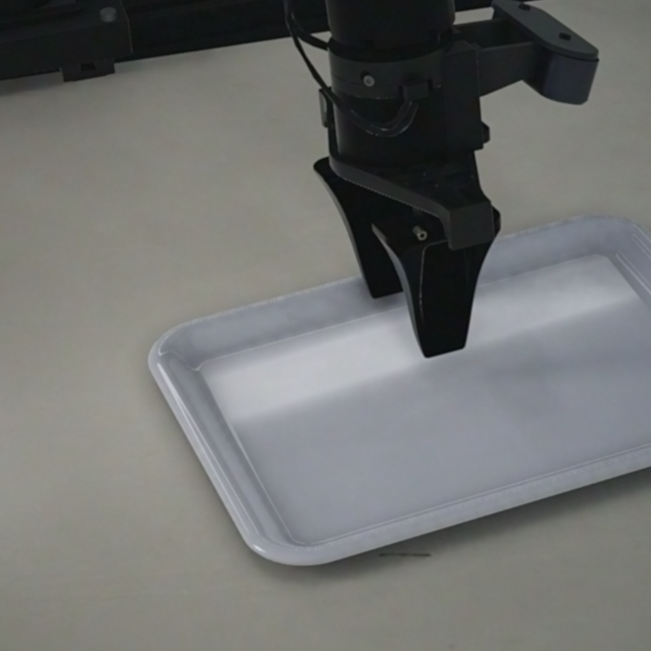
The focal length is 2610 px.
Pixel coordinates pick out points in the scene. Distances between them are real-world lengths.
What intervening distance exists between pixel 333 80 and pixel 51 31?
1.089 ft

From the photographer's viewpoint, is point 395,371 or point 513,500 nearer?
point 513,500

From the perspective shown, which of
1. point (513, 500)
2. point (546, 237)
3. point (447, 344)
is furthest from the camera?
point (546, 237)

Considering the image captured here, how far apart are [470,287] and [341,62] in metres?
0.120

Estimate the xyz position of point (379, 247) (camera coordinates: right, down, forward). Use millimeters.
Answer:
(26, -37, 1254)

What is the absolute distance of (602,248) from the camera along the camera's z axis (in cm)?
130.0

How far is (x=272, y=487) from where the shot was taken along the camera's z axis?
3.825 feet

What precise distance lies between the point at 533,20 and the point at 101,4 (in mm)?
355

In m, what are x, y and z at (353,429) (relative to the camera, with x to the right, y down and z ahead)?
(0.013, 0.048, 1.196)

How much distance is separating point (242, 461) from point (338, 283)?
131mm

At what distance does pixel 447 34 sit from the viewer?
46.59 inches

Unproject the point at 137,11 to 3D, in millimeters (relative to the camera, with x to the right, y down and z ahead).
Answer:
(-114, -191, 1593)

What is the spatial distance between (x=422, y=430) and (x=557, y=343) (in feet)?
0.296

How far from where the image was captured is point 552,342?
1.240m

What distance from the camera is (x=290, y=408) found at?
47.73 inches

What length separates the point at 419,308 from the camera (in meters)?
1.190

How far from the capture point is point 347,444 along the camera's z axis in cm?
118.7

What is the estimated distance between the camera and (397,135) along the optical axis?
3.826 feet

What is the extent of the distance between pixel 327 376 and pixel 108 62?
1.075 feet

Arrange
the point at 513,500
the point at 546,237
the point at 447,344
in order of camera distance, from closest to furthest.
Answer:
the point at 513,500 → the point at 447,344 → the point at 546,237

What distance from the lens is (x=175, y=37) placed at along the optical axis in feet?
5.225

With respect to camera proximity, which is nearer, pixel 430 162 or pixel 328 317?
pixel 430 162
